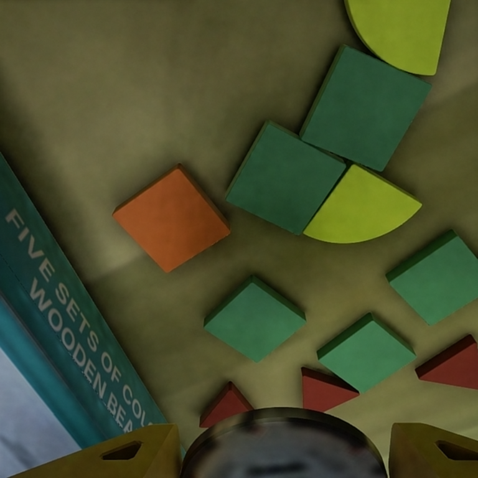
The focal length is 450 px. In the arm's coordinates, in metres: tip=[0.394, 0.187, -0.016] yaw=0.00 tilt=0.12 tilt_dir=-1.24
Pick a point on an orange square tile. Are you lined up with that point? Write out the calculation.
Orange square tile: at (177, 198)
Going straight down, the gripper lands at: (261, 251)
Error right in the picture ≈ -0.024 m
Error up in the picture ≈ 0.023 m
Picture right, in the arm's axes = (cos(yaw), sin(yaw)) = (cos(0.00), sin(0.00)) = (1.000, 0.000)
Picture up, in the arm's axes = (-sin(yaw), cos(yaw)) = (0.000, 1.000)
Move = error right * picture right + error up * picture up = -0.024 * (1.000, 0.000) + 0.023 * (0.000, 1.000) = (-0.024, 0.023) m
Goal = tip + move = (0.394, 0.187) + (-0.024, 0.023) = (0.370, 0.210) m
Length of the move = sqrt((-0.024)^2 + 0.023^2) = 0.033 m
Lined up (within 0.02 m)? 0.033 >= 0.02, so no
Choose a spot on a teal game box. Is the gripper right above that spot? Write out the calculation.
Teal game box: at (46, 272)
Going straight down, the gripper lands at: (261, 251)
Error right in the picture ≈ -0.063 m
Error up in the picture ≈ 0.007 m, after correcting for the viewing angle (in raw pixels, the point is below the landing spot)
Picture right, in the arm's axes = (cos(yaw), sin(yaw)) = (cos(0.00), sin(0.00)) = (1.000, 0.000)
Picture up, in the arm's axes = (-sin(yaw), cos(yaw)) = (0.000, 1.000)
Move = error right * picture right + error up * picture up = -0.063 * (1.000, 0.000) + 0.007 * (0.000, 1.000) = (-0.063, 0.007) m
Goal = tip + move = (0.394, 0.187) + (-0.063, 0.007) = (0.331, 0.194) m
Length of the move = sqrt((-0.063)^2 + 0.007^2) = 0.063 m
Lined up (within 0.02 m)? 0.063 >= 0.02, so no
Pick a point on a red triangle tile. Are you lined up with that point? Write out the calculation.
Red triangle tile: at (447, 363)
Going straight down, the gripper lands at: (261, 251)
Error right in the picture ≈ 0.066 m
Error up in the picture ≈ -0.048 m
Picture right, in the arm's axes = (cos(yaw), sin(yaw)) = (cos(0.00), sin(0.00)) = (1.000, 0.000)
Picture up, in the arm's axes = (-sin(yaw), cos(yaw)) = (0.000, 1.000)
Move = error right * picture right + error up * picture up = 0.066 * (1.000, 0.000) + (-0.048) * (0.000, 1.000) = (0.066, -0.048) m
Goal = tip + move = (0.394, 0.187) + (0.066, -0.048) = (0.460, 0.139) m
Length of the move = sqrt(0.066^2 + (-0.048)^2) = 0.082 m
Lined up (within 0.02 m)? 0.082 >= 0.02, so no
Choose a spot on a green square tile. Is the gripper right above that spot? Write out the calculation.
Green square tile: at (242, 320)
Going straight down, the gripper lands at: (261, 251)
Error right in the picture ≈ -0.008 m
Error up in the picture ≈ -0.023 m
Picture right, in the arm's axes = (cos(yaw), sin(yaw)) = (cos(0.00), sin(0.00)) = (1.000, 0.000)
Picture up, in the arm's axes = (-sin(yaw), cos(yaw)) = (0.000, 1.000)
Move = error right * picture right + error up * picture up = -0.008 * (1.000, 0.000) + (-0.023) * (0.000, 1.000) = (-0.008, -0.023) m
Goal = tip + move = (0.394, 0.187) + (-0.008, -0.023) = (0.386, 0.164) m
Length of the move = sqrt((-0.008)^2 + (-0.023)^2) = 0.024 m
Lined up (within 0.02 m)? 0.024 >= 0.02, so no
